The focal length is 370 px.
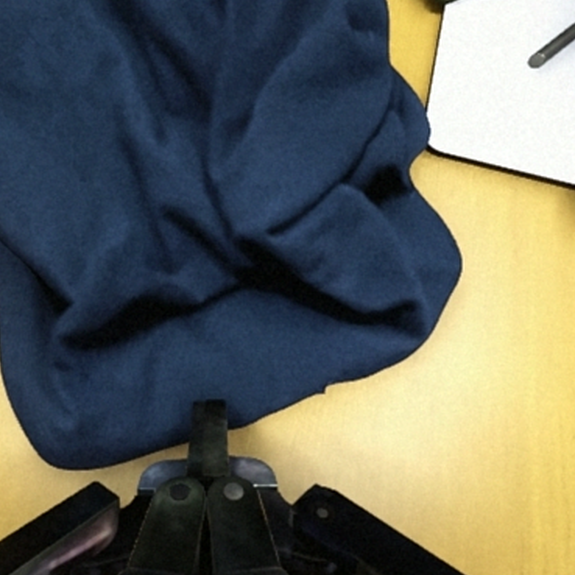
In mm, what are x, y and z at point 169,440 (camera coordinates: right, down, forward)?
(-42, 52, 125)

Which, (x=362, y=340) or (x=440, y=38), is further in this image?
(x=440, y=38)

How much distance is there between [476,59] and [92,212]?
0.649 feet

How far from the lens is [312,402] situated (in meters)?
0.143

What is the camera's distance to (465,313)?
0.539ft

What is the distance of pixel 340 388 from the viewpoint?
0.481 ft

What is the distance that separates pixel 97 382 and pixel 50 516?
0.042 metres

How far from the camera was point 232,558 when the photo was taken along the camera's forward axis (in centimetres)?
7.1

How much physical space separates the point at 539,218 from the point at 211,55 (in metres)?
0.153

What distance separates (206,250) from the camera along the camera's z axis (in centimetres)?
12.9

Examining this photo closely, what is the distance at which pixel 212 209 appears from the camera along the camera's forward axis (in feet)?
0.392

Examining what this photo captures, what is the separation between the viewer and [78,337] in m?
0.104

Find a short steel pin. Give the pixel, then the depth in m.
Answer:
(572, 31), 0.203 m

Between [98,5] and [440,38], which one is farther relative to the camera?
[440,38]

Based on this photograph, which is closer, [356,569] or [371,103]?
[356,569]

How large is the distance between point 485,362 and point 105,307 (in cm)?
14.0

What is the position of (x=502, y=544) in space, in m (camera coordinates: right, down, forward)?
(0.065, 0.082, 0.143)

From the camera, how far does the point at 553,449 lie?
0.508 ft
